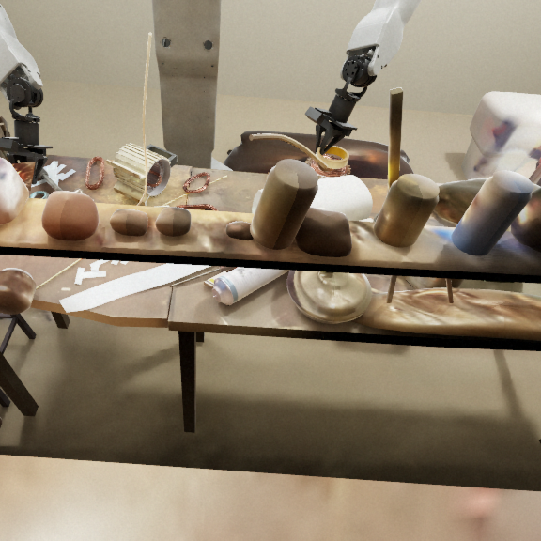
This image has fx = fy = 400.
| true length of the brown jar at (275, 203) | 15.1 cm |
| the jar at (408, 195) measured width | 7.8 cm |
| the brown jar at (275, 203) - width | 8.0 cm |
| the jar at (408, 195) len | 12.9 cm |
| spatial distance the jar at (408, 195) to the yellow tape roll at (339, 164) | 43.4 cm |
